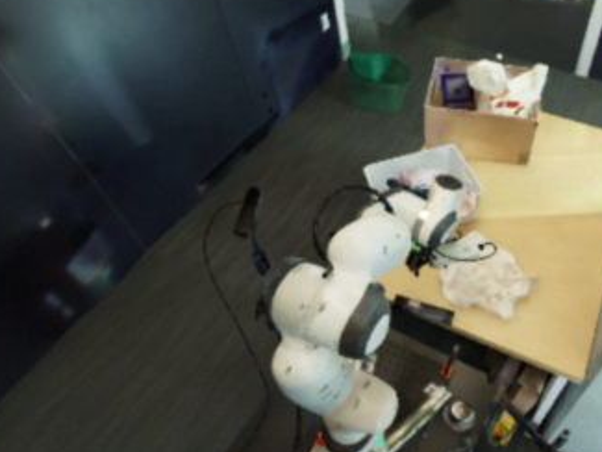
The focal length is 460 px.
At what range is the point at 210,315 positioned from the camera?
2576 millimetres

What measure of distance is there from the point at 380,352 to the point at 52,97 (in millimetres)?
1682

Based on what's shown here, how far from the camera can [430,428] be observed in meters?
1.271

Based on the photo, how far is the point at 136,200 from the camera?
273.6 cm

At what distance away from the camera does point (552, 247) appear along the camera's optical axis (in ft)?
4.989

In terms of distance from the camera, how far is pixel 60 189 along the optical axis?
240.3 centimetres

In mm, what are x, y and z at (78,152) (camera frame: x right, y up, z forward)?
(-861, 328, 2404)

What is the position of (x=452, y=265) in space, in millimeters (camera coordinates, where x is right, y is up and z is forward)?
(557, -142, 1554)

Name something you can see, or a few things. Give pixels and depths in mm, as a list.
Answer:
- white plastic bag (484, 75): 1635 mm

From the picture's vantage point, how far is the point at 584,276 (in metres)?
1.415

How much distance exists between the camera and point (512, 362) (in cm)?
171.0

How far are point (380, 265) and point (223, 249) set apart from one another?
2.135m

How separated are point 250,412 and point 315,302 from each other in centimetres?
165.2

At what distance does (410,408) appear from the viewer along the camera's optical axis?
4.298 ft
